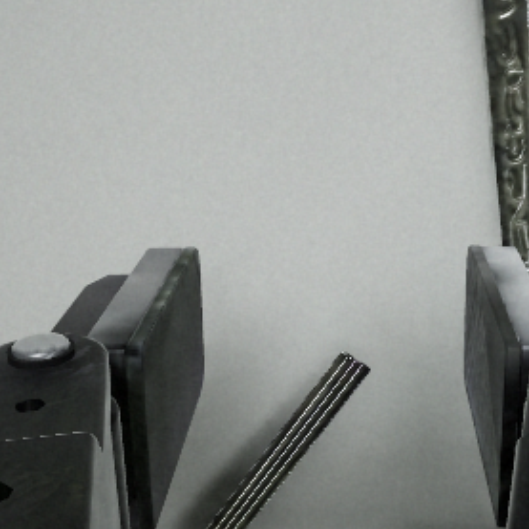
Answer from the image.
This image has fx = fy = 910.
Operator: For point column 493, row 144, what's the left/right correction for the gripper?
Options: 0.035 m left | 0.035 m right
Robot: 0.035 m right
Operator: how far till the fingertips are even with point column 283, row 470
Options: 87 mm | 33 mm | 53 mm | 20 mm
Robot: 87 mm
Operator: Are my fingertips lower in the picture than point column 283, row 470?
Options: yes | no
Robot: no
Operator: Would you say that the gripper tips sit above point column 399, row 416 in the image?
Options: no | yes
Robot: yes
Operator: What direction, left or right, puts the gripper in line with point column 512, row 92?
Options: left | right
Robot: right
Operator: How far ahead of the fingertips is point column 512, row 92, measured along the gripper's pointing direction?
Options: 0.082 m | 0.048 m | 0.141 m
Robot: 0.082 m
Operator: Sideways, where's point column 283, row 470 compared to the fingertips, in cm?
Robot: 1.6 cm left
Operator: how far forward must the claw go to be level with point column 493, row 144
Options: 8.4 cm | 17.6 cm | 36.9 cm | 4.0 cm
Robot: 8.4 cm
